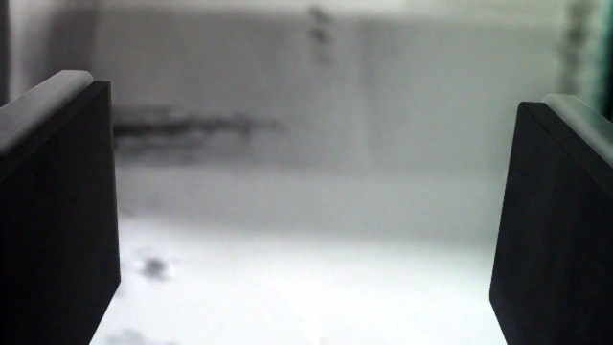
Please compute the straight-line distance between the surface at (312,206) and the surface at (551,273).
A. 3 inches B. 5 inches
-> A
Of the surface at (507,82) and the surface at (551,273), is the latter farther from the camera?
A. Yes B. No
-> B
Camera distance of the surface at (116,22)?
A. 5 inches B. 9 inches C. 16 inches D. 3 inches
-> A
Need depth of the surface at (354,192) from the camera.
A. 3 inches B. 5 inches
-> B
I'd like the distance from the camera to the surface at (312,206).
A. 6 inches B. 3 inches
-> A
